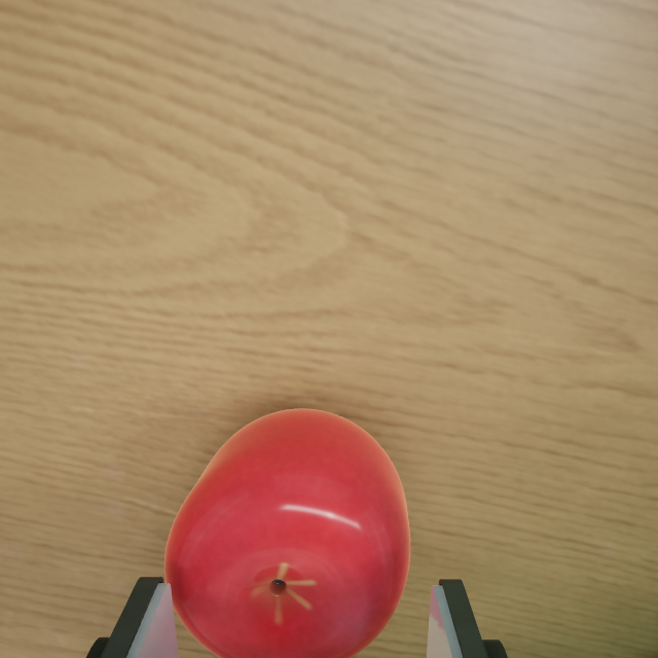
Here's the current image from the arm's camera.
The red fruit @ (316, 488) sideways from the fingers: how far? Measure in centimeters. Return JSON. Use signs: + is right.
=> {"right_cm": 0.4}
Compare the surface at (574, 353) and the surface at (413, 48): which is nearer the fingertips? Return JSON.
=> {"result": "surface at (574, 353)"}
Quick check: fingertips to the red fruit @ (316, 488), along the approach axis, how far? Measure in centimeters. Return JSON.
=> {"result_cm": 0.8}
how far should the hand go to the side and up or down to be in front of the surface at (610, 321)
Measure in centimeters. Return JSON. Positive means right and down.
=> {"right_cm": 11.0, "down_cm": -5.7}
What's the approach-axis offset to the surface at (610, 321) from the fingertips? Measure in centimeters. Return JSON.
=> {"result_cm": 7.2}
